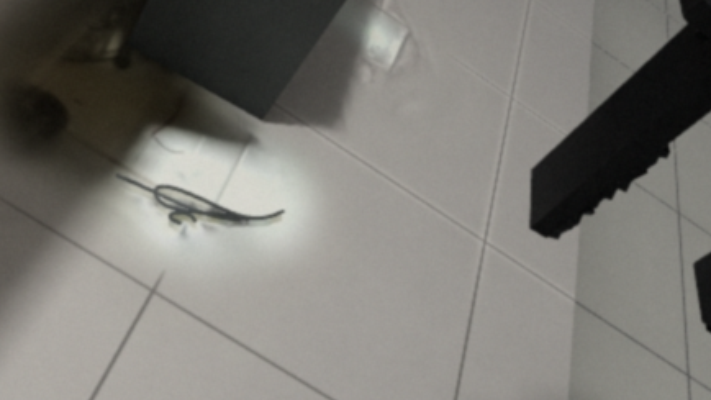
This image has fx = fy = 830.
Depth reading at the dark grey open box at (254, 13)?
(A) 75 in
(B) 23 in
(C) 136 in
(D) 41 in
D
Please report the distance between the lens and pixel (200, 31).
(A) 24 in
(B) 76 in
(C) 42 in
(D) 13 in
C
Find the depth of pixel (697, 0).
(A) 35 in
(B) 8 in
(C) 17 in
B
